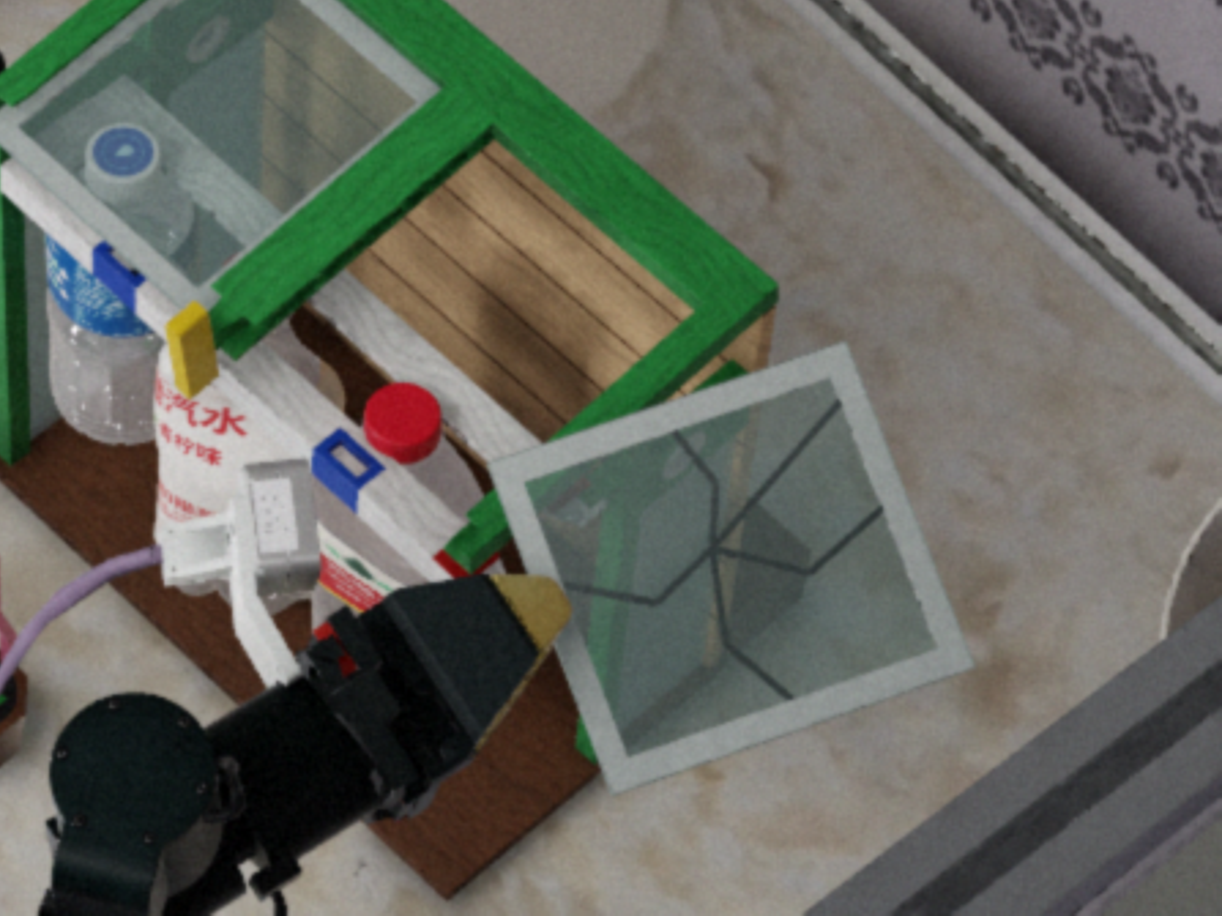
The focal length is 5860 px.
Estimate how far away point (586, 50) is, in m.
2.687
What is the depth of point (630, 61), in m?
2.684
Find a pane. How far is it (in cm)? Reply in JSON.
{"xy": [192, 146], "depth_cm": 231.5}
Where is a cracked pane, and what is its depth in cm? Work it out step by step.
Pixel: (772, 534)
Edge pixels: (672, 399), (790, 733)
Size in the image = √((790 − 672)² + (733 − 399)²) = 354 px
Real size ≈ 12.8 cm
Distance from the camera = focal length × real size ÷ size in the image = 5860 × 12.8 ÷ 354 = 211.9 cm
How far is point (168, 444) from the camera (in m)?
2.403
